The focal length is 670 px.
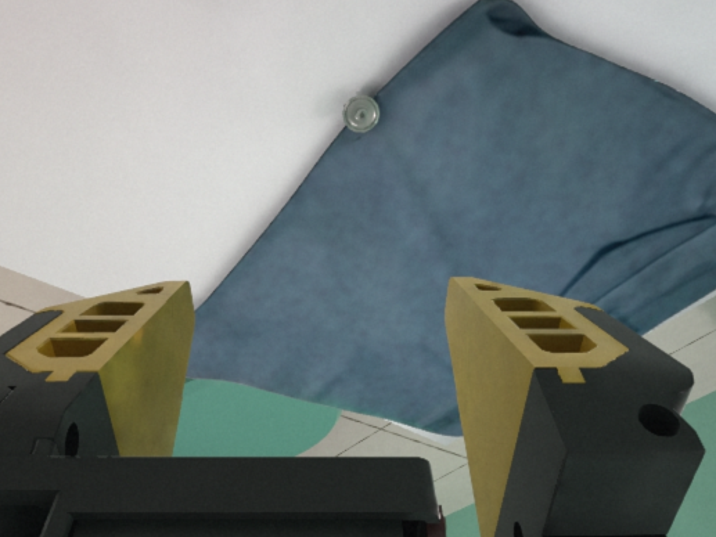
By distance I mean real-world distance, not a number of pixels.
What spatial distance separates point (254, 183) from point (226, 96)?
61mm

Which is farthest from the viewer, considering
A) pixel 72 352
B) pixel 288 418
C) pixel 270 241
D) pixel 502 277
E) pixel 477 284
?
pixel 288 418

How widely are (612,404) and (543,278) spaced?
0.377m

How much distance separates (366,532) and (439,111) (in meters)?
0.291

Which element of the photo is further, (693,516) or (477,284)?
(693,516)

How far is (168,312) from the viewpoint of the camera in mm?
149

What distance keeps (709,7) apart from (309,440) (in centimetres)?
107.5

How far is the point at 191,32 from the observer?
301 mm

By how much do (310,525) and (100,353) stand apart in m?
0.053

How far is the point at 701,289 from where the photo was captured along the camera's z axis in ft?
1.746

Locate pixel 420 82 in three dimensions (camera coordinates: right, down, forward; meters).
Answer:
(0.031, -0.093, 0.334)

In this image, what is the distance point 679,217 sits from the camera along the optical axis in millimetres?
452

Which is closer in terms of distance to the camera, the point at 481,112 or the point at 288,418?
the point at 481,112

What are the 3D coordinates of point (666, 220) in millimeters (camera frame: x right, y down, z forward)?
(202, -32, 450)

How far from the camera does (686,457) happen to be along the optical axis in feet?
0.327

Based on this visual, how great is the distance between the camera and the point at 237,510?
8.3cm

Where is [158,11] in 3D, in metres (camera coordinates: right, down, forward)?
(-0.088, -0.114, 0.290)

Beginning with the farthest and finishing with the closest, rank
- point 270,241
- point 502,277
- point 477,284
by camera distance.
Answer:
point 502,277 → point 270,241 → point 477,284

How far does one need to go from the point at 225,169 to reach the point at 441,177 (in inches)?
4.79

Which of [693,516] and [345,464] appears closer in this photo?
[345,464]

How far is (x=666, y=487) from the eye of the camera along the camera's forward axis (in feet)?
0.339

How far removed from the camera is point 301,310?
17.75 inches

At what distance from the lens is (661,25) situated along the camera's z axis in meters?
0.355
